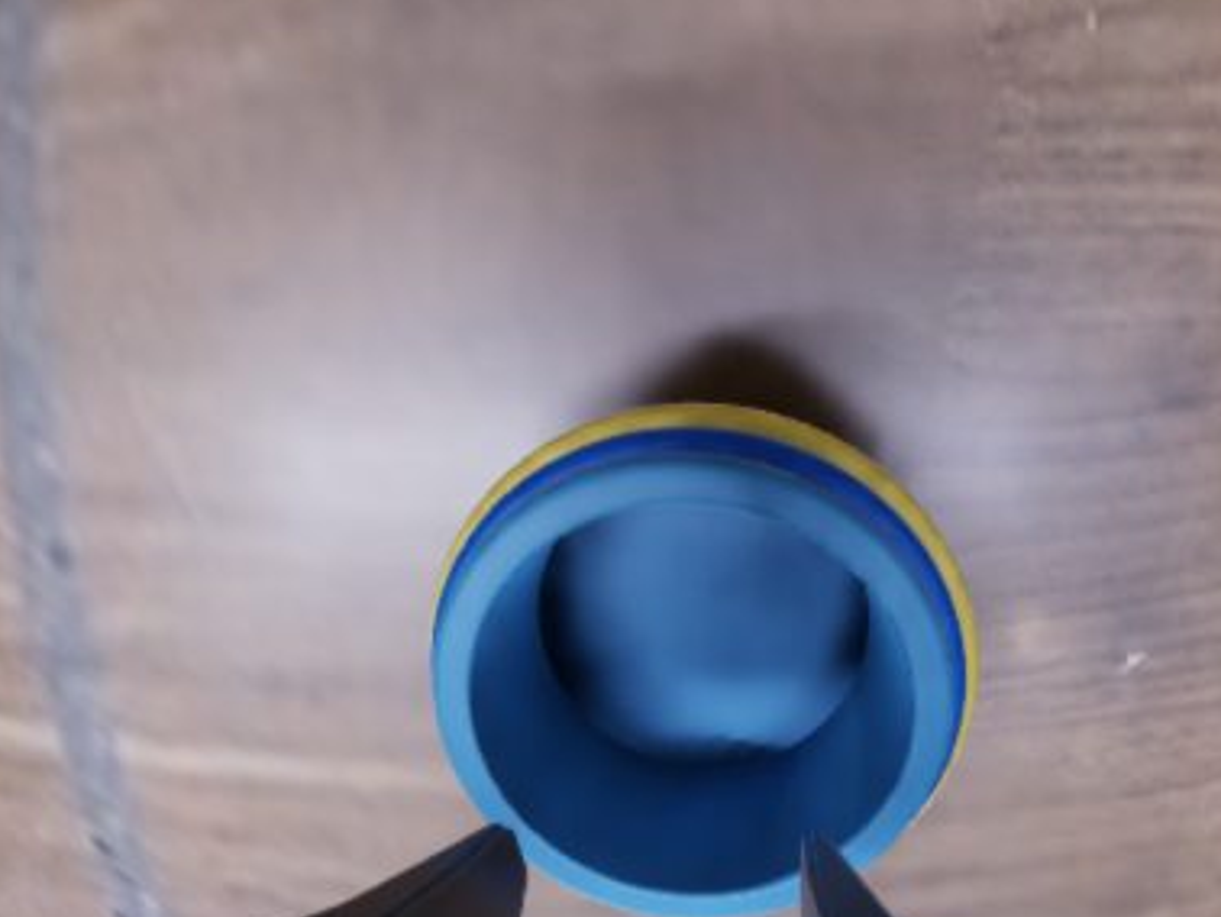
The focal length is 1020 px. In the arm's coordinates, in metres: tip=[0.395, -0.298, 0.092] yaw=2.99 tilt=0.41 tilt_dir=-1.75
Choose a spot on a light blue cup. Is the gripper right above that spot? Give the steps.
Light blue cup: at (621, 628)
Going straight down, the gripper lands at: (691, 642)
Gap right in the picture ≈ -0.013 m
Gap up in the picture ≈ 0.003 m
Picture right, in the arm's axes = (cos(yaw), sin(yaw)) = (cos(2.99), sin(2.99)) = (-0.989, 0.151)
Picture up, in the arm's axes = (-sin(yaw), cos(yaw)) = (-0.151, -0.989)
Move = gap right × picture right + gap up × picture up = -0.013 × (-0.989, 0.151) + 0.003 × (-0.151, -0.989) = (0.012, -0.005) m
New position = tip + move = (0.395, -0.298) + (0.012, -0.005) = (0.407, -0.303) m
Distance to move = √(0.012² + (-0.005)²) = 0.013 m
Lined up (within 0.02 m)? 0.013 < 0.02, so yes
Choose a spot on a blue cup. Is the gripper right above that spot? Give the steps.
Blue cup: at (747, 443)
Going straight down, the gripper lands at: (691, 642)
Gap right in the picture ≈ 0.011 m
Gap up in the picture ≈ 0.044 m
Picture right, in the arm's axes = (cos(yaw), sin(yaw)) = (cos(2.99), sin(2.99)) = (-0.989, 0.151)
Picture up, in the arm's axes = (-sin(yaw), cos(yaw)) = (-0.151, -0.989)
Move = gap right × picture right + gap up × picture up = 0.011 × (-0.989, 0.151) + 0.044 × (-0.151, -0.989) = (-0.018, -0.042) m
New position = tip + move = (0.395, -0.298) + (-0.018, -0.042) = (0.377, -0.340) m
Distance to move = √((-0.018)² + (-0.042)²) = 0.046 m
Lined up (within 0.02 m)? 0.046 ≥ 0.02, so no
